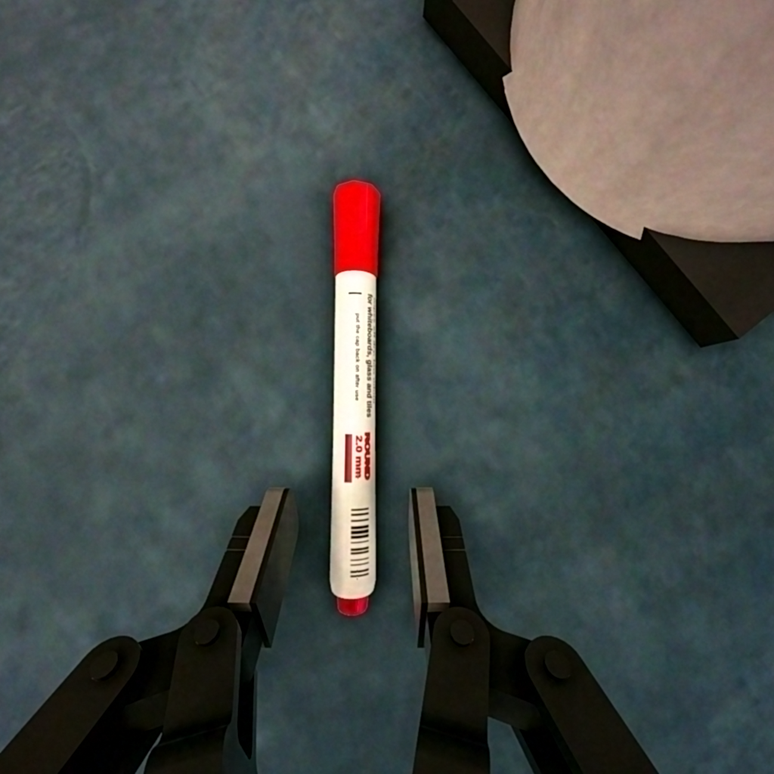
<question>my fingertips and the spot at pixel column 585, row 456, less than 20 centimeters apart? (yes/no)</question>
<answer>yes</answer>
<question>Forward gap along the gripper's pointing direction between gripper tips and the red capped marker at column 349, row 515 (centimetres)?</question>
<answer>0.5</answer>
<question>So is the spot at pixel column 312, row 450 left of the fingers, or right of them?</question>
<answer>left</answer>
<question>I'm aiming for the spot at pixel column 44, row 36: left or right from here?</question>
<answer>left</answer>
<question>how far in front of the tool tip is the spot at pixel column 312, row 450, along the approach
(in centimetres)</question>
<answer>3.0</answer>
